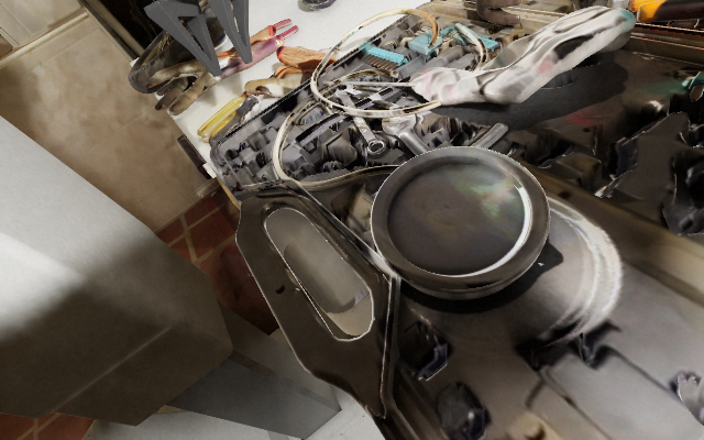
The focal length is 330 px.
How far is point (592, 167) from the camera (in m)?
0.227
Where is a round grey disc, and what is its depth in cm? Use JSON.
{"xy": [422, 221], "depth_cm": 21.2}
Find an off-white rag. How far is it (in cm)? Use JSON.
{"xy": [530, 70], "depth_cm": 24.6}
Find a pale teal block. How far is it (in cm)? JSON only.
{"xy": [420, 44], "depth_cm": 38.4}
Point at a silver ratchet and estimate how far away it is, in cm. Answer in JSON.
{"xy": [395, 128], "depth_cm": 30.8}
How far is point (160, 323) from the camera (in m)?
0.346
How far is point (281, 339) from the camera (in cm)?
100.7
